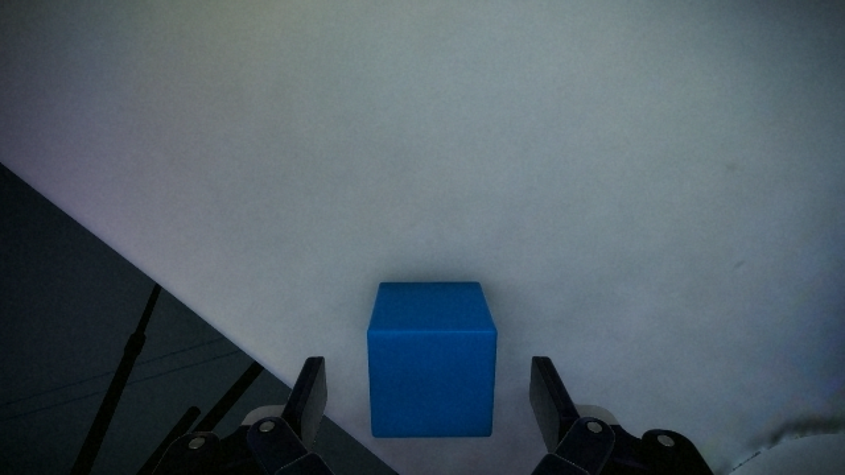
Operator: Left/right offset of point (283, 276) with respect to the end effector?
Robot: left by 7.1 cm
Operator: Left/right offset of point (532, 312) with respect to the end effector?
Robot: right by 5.3 cm
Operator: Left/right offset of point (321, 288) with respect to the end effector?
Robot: left by 5.3 cm
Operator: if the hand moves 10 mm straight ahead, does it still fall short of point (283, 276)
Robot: yep
